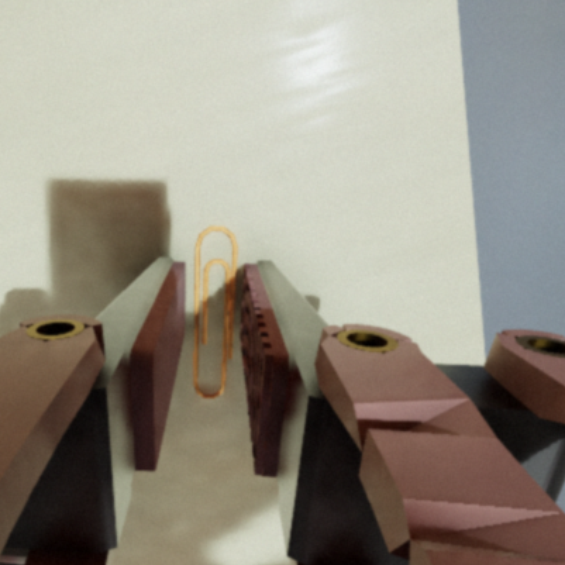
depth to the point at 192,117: 10 cm.
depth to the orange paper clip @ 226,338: 11 cm.
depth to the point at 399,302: 12 cm.
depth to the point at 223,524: 13 cm.
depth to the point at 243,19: 10 cm.
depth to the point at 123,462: 5 cm.
